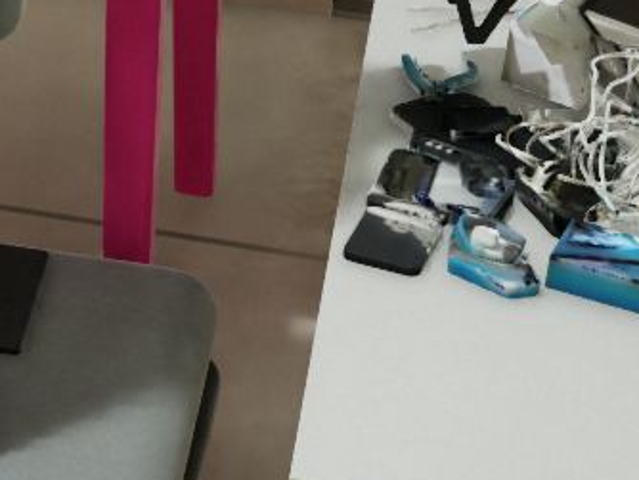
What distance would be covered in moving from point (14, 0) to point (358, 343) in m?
0.35

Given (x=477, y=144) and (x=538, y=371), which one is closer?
(x=538, y=371)

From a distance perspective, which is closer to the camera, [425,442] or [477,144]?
[425,442]

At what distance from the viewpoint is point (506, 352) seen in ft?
9.88

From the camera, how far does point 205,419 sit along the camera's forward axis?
326.9 centimetres

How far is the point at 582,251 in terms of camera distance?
3.09 metres

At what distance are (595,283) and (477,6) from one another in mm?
462

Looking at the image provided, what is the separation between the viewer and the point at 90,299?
10.567ft

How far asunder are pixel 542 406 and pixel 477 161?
298mm

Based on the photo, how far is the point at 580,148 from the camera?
3.15 m

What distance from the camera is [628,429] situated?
294.1 centimetres

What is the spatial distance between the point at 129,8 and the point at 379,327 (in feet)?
1.29

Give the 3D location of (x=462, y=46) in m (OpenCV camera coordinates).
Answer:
(0.118, -0.160, 3.407)

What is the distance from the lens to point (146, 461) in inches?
119.84

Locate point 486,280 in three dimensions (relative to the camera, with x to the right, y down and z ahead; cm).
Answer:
(12.5, 3.0, 307.6)

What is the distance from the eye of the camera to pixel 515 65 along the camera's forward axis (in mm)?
3349

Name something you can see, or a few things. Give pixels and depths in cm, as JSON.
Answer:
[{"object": "white phone box", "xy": [620, 2], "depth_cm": 329.1}, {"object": "blue edged phone", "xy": [437, 188], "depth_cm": 316.6}, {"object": "blue picture box", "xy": [584, 245], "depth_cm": 309.7}]
